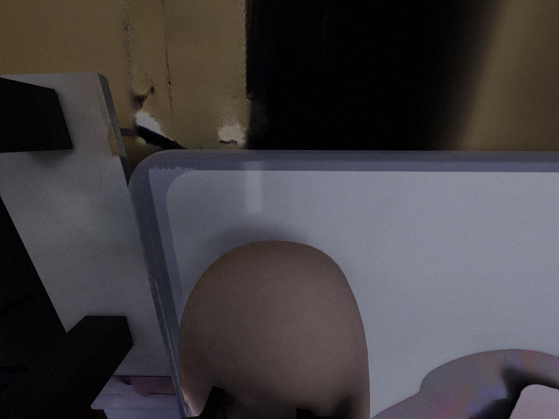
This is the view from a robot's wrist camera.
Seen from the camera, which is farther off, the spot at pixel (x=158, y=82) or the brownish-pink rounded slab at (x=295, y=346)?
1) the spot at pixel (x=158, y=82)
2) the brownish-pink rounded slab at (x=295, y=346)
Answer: 1
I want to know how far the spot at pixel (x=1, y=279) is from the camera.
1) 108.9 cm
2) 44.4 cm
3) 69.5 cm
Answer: 1
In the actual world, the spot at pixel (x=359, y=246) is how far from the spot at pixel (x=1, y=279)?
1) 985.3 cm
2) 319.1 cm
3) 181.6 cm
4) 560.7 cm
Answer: 3
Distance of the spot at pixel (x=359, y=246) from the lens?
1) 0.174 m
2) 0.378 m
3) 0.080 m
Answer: 1
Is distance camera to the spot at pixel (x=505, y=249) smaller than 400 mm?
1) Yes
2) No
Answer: 1
